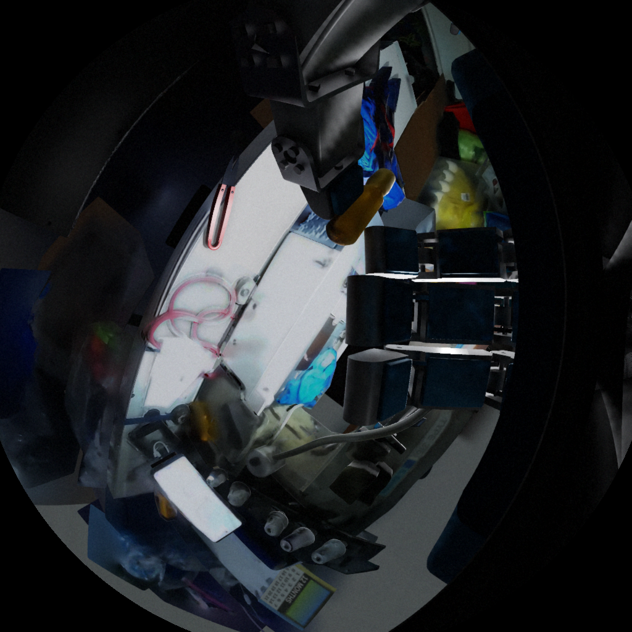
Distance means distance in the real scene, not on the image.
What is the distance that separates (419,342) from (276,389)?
19.8cm

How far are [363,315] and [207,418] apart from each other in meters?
0.327

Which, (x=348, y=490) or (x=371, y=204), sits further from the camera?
(x=348, y=490)

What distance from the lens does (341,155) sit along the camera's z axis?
3.05 inches

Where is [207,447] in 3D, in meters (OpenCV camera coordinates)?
(-0.166, 0.201, 0.292)

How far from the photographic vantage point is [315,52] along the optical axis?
0.028m

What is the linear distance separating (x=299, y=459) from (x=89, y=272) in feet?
1.979

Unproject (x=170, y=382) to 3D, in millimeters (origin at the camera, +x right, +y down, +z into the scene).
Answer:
(-203, 94, 275)

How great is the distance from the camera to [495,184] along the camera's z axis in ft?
1.304

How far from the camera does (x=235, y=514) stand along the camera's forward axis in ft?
0.876

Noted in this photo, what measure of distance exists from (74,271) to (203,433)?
1.584ft

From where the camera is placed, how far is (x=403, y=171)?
1.428 feet

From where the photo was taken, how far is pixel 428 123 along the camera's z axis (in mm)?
401

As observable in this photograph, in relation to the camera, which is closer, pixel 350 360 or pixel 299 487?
pixel 350 360

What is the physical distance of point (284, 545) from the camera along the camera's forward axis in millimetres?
162

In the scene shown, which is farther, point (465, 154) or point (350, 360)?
point (465, 154)

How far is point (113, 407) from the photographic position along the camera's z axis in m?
0.333
